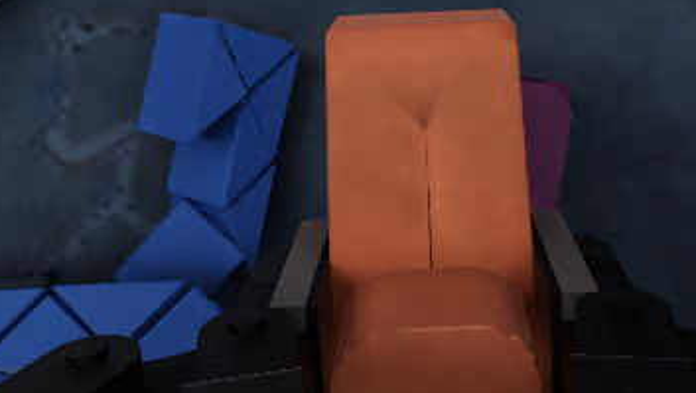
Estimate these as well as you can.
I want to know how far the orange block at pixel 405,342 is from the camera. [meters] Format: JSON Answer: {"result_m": 0.116}
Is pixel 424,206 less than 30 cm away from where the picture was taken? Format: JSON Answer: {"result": true}
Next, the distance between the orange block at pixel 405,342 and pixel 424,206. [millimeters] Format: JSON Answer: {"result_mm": 26}
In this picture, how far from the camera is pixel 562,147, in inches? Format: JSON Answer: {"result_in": 8.9}
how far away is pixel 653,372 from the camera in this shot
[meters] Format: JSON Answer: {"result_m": 0.086}
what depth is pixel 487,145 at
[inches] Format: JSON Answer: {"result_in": 5.3}
